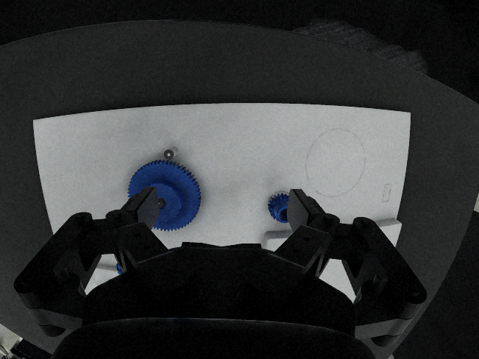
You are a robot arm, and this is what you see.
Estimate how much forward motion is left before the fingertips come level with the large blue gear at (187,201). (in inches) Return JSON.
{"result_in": 1.2}
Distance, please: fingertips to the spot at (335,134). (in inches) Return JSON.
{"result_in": 4.4}
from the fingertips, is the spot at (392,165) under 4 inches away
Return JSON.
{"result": false}
